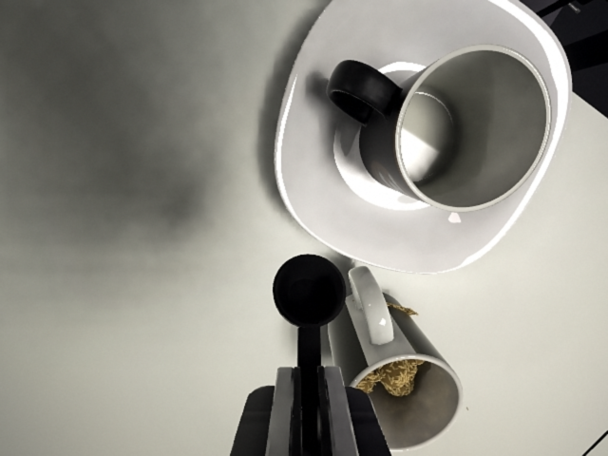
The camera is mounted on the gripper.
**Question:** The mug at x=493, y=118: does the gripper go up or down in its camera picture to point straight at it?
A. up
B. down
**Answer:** A.

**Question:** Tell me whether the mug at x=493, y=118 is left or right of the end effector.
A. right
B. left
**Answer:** A.

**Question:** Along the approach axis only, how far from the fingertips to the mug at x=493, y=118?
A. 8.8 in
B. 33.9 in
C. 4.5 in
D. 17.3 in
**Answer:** C.

